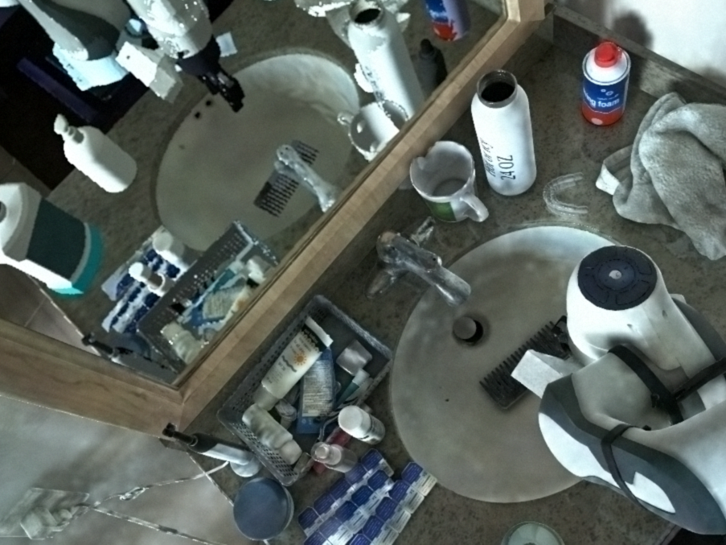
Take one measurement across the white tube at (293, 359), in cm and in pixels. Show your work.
Real size ≈ 11.7 cm
Edges: (267, 390), (321, 328)
Size in the image = √((321 - 267)² + (390 - 328)²) = 82 px
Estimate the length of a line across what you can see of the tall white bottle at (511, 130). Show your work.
Real size ≈ 7.1 cm
Edges: (477, 137), (531, 127)
Size in the image = √((531 - 477)² + (137 - 127)²) = 55 px
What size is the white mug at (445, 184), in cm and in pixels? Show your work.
Real size ≈ 12.5 cm
Edges: (434, 143), (456, 221)
Size in the image = √((456 - 434)² + (221 - 143)²) = 81 px
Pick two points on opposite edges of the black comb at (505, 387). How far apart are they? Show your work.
Real size ≈ 6.1 cm
Edges: (491, 371), (516, 400)
Size in the image = √((516 - 491)² + (400 - 371)²) = 38 px
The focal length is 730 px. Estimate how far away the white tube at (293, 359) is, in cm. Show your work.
Distance = focal length · real size / size in the image = 730 · 11.7 / 82 = 104.2 cm
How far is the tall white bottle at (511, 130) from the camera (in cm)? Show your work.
Distance = focal length · real size / size in the image = 730 · 7.1 / 55 = 94.2 cm
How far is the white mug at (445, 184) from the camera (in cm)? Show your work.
Distance = focal length · real size / size in the image = 730 · 12.5 / 81 = 112.7 cm
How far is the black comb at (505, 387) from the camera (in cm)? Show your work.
Distance = focal length · real size / size in the image = 730 · 6.1 / 38 = 117.2 cm
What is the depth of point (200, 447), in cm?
90.5
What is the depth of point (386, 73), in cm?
91.7
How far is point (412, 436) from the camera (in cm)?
108.8
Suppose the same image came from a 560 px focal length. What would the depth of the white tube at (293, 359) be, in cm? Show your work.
Distance = focal length · real size / size in the image = 560 · 11.7 / 82 = 79.9 cm
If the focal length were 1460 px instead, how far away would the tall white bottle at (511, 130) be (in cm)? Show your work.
Distance = focal length · real size / size in the image = 1460 · 7.1 / 55 = 188.5 cm
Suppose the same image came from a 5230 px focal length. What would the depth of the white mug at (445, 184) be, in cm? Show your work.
Distance = focal length · real size / size in the image = 5230 · 12.5 / 81 = 807.1 cm
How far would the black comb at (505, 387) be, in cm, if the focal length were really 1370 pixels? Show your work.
Distance = focal length · real size / size in the image = 1370 · 6.1 / 38 = 219.9 cm
